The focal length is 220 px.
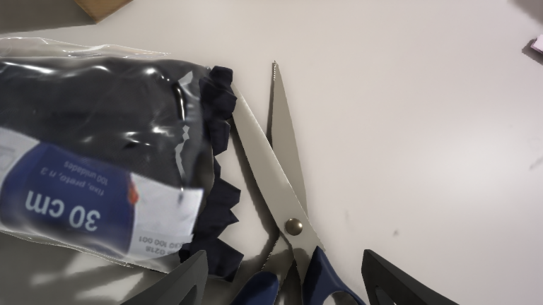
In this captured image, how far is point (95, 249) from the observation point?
0.13 meters

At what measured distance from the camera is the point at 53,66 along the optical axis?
0.14 m

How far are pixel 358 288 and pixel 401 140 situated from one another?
0.10m

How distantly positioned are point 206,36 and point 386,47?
0.15m

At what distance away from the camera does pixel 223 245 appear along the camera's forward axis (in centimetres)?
13.8

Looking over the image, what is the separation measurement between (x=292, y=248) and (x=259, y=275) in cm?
2.5

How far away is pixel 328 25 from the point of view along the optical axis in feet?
0.59

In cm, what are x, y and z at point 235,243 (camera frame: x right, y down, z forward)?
(-2.4, 6.1, 14.4)

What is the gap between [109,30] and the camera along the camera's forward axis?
186 millimetres

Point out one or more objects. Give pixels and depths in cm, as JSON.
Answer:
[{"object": "blue handled scissors", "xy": [276, 182], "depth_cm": 14.3}]

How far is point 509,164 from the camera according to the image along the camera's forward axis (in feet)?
0.49

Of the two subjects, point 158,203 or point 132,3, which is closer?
point 158,203

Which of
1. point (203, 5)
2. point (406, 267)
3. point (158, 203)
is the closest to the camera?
point (158, 203)

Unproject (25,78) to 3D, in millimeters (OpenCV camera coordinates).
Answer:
(-152, -46, 134)

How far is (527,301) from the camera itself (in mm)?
130

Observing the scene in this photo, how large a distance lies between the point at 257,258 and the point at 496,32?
252 mm

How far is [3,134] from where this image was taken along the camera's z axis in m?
0.13

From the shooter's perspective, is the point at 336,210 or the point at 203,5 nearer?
the point at 336,210
